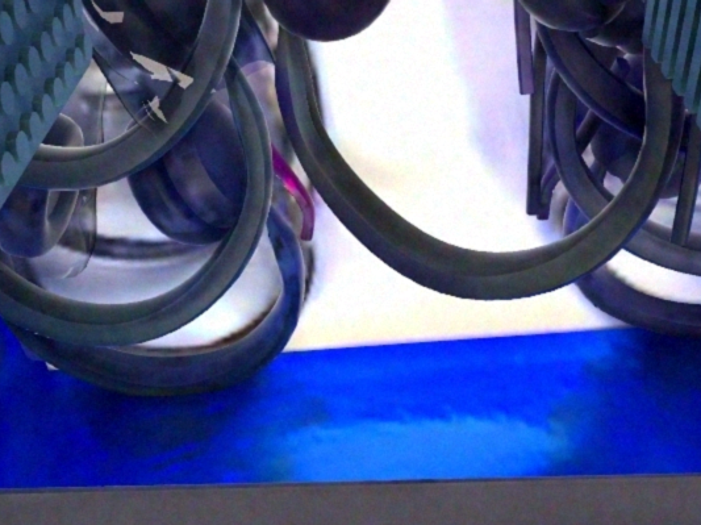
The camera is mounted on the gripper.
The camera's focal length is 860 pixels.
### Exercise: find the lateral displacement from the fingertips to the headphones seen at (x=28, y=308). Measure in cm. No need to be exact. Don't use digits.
Fifteen centimetres left.

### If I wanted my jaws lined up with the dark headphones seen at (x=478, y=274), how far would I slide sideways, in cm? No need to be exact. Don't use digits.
Five centimetres right.

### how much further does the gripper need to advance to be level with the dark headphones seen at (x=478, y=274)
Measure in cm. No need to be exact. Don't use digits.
Eighteen centimetres.

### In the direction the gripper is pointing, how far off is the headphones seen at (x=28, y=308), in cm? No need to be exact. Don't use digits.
Twenty centimetres.

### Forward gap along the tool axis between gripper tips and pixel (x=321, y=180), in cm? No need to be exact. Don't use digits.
Twenty-three centimetres.

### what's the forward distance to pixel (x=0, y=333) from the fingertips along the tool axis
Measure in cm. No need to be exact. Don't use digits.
Twenty-six centimetres.

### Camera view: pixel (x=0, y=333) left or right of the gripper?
Left.

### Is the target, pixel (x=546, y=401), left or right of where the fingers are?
Right.

